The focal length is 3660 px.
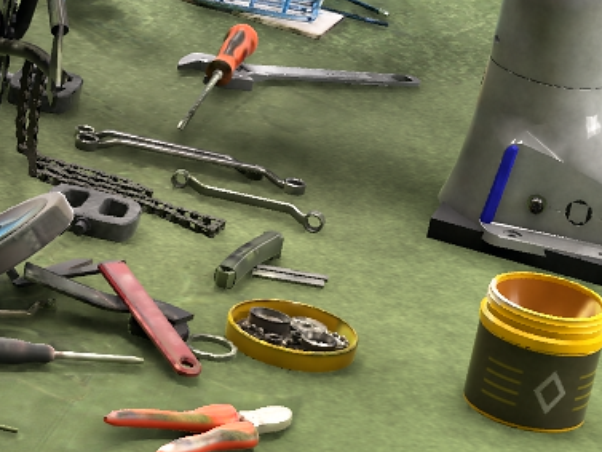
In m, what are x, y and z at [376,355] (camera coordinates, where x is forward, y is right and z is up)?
(2.905, 0.060, -0.103)

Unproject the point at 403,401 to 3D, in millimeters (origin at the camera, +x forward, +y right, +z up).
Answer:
(2828, 79, -136)

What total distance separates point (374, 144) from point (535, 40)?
29.5 cm

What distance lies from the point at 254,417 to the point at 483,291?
0.435 metres

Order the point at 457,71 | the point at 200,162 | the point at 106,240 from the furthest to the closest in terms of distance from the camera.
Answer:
1. the point at 457,71
2. the point at 200,162
3. the point at 106,240

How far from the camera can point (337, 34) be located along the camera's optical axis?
3688mm

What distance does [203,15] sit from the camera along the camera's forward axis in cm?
366.0

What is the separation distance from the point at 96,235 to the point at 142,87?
417mm

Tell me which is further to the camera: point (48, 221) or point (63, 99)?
point (63, 99)

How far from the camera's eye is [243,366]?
2.830 m

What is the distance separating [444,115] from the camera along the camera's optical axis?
3.510 metres

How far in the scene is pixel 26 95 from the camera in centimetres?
314.0

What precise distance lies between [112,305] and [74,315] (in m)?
0.042

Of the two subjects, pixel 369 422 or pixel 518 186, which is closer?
pixel 369 422

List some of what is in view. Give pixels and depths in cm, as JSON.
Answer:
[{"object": "yellow rimmed tub", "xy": [543, 379], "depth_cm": 280.3}, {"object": "orange handled cutters", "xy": [219, 432], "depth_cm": 266.2}, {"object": "silver adjustable wrench", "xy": [246, 71], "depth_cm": 347.2}]

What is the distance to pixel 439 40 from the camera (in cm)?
373.7

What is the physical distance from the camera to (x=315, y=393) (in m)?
2.808

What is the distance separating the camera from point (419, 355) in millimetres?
2923
